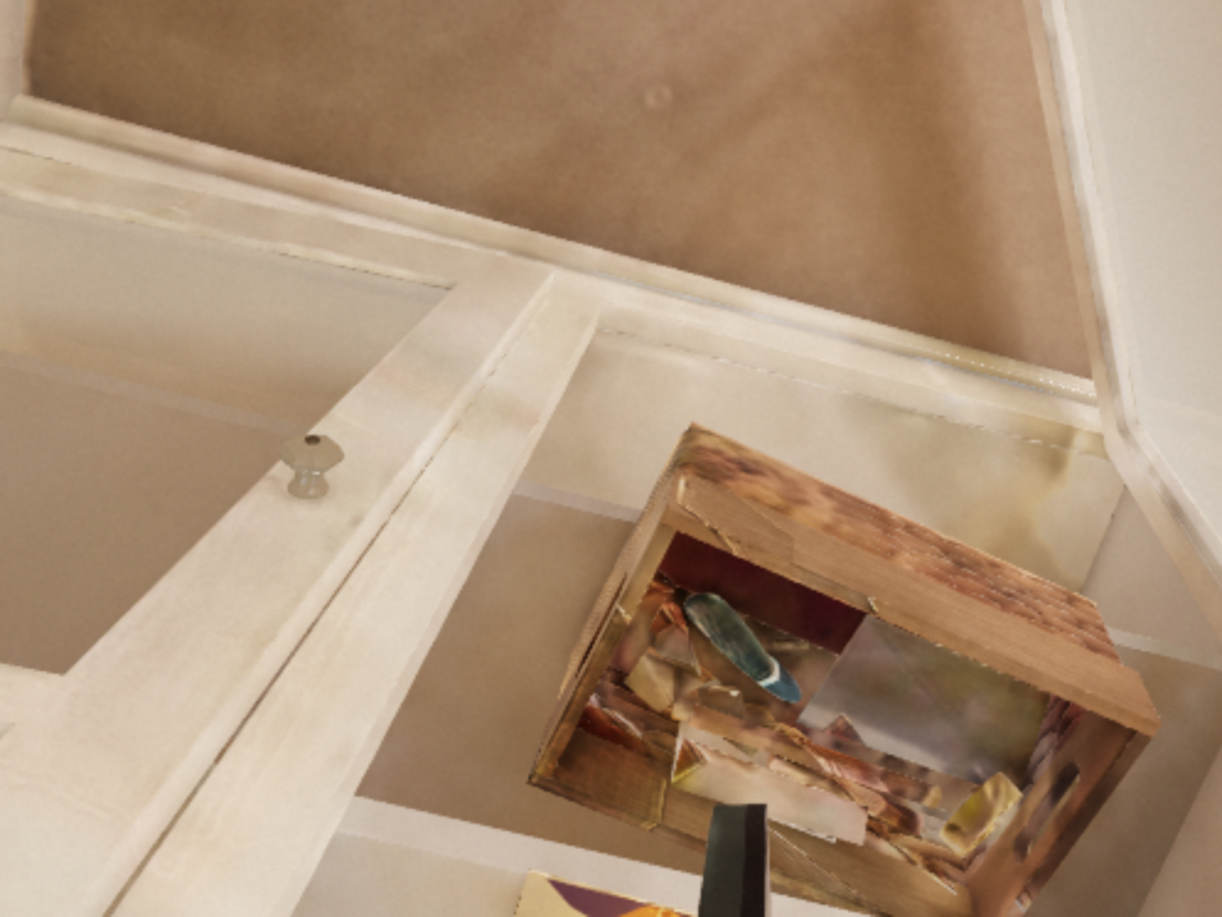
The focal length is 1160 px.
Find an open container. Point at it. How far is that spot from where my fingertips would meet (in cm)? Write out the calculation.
Where the fingertips would meet: pixel (1018, 846), depth ≈ 15.7 cm
Open container: pixel (935, 726), depth ≈ 69.5 cm
Forward = object depth - fingertip depth = 69.5 - 15.7 = 53.8 cm
Right of the fingertips ≈ 6.9 cm
Down from the fingertips ≈ 15.3 cm
Distance = sqrt(forward^2 + right^2 + down^2) = sqrt(53.8^2 + 6.9^2 + 15.3^2) = 56.4 cm
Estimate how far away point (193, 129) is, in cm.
105.0
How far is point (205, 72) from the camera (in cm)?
103.3
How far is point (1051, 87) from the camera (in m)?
0.868
